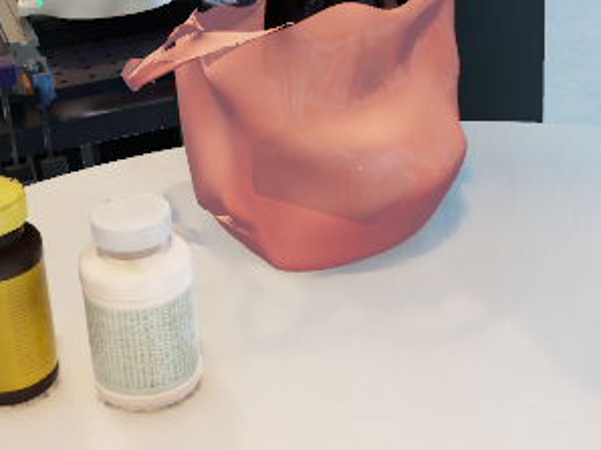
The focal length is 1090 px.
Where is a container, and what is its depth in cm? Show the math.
Position in the image: (132, 303)
Opposite edges: (133, 250), (152, 407)
Apparent size = √((152 − 133)² + (407 − 250)²) = 158 px
Physical size ≈ 7.9 cm
Distance from the camera = focal length × physical size ÷ apparent size = 1090 × 7.9 ÷ 158 = 54.5 cm
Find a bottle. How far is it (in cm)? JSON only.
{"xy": [25, 346], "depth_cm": 52.5}
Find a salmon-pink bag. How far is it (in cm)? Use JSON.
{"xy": [335, 170], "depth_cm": 58.2}
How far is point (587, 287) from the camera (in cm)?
60.2
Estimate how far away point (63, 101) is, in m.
0.963
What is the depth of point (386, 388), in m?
0.530
